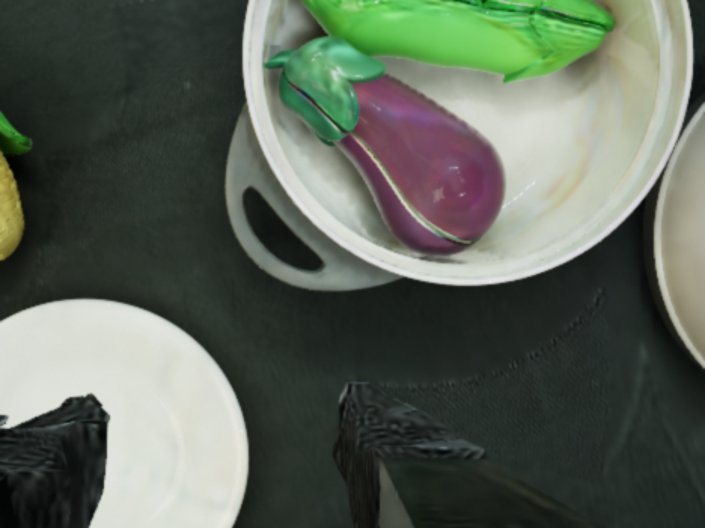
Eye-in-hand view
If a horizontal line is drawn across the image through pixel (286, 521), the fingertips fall above it.
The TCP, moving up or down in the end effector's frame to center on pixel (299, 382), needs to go 3.6 inches down.
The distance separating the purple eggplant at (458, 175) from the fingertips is 5.3 inches.
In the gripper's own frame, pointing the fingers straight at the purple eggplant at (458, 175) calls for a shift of 2.0 inches to the right and 0.6 inches down.
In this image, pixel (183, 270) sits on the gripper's left.
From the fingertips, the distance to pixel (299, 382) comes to 6.3 inches.
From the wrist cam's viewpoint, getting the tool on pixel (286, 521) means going down.
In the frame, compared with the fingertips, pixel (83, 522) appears lower.
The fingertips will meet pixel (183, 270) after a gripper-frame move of 1.2 inches to the left, 2.2 inches down and 5.8 inches forward.
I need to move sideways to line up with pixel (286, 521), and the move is 0.1 inches to the right.
